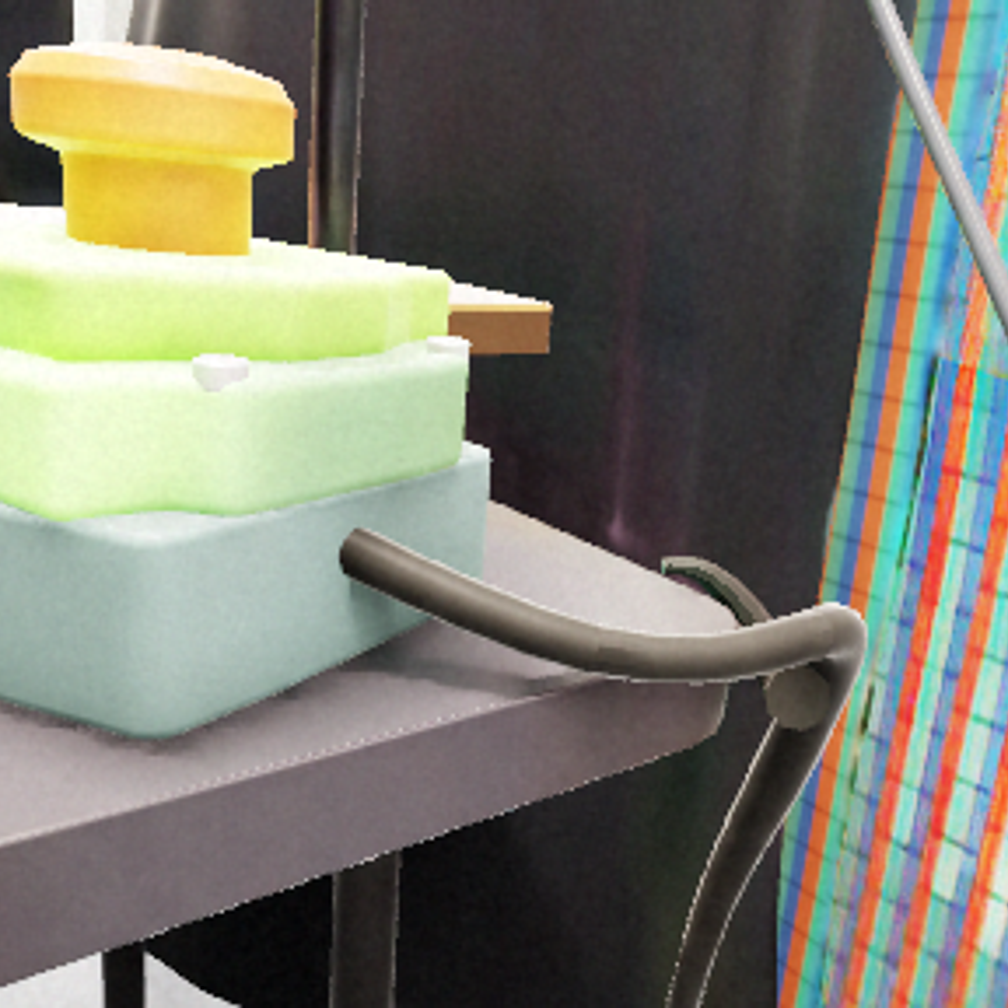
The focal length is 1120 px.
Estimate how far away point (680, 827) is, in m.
0.846
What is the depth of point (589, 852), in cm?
89.2
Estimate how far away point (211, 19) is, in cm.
100.6
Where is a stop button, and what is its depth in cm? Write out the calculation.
Position in the image: (82, 467)
Edge pixels: (92, 42), (164, 738)
Span in pixels = √((164 − 92)² + (738 − 42)²) = 700 px
Physical span ≈ 9.7 cm
Distance from the camera = focal length × physical span / span in pixels = 1120 × 9.7 / 700 = 15.5 cm
